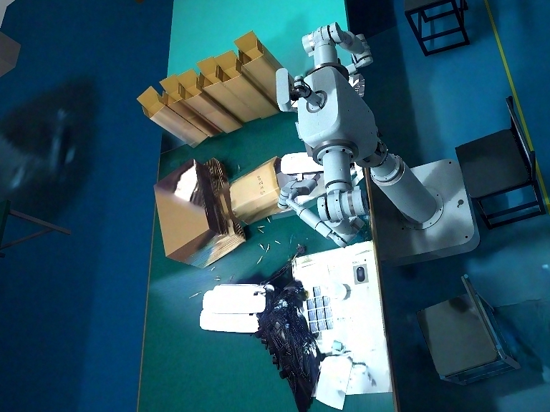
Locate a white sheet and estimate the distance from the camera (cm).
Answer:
(334, 366), 206.0 cm

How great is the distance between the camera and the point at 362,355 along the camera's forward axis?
203.9cm

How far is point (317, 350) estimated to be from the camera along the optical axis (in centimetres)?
214.9

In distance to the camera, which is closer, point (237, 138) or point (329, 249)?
point (329, 249)

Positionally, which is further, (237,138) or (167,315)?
(237,138)

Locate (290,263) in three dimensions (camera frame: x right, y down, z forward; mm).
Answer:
(78, 290, 2396)

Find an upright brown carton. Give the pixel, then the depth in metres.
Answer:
(233,74), 2.637 metres

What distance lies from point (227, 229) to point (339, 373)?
37.41 inches

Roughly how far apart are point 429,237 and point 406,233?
126 millimetres

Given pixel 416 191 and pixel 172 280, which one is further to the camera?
pixel 172 280

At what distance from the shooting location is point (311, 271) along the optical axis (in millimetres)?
2323

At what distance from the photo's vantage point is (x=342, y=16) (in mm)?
2832

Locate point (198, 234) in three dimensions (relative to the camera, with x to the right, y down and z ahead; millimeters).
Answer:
(-390, 148, 2434)

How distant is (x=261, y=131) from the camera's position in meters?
2.85

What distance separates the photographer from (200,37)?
3.55 meters

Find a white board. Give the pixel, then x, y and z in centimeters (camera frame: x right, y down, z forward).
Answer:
[357,331], at (36.3, 55.2, 208.9)

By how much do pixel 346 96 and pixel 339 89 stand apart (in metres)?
0.04

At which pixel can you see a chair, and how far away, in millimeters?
(457, 319), 2153 millimeters

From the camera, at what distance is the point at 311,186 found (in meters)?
2.27

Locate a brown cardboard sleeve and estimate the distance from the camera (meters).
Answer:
(251, 207), 2.502 meters

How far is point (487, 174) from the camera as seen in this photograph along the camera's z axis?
7.596 ft

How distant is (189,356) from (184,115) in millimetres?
1393
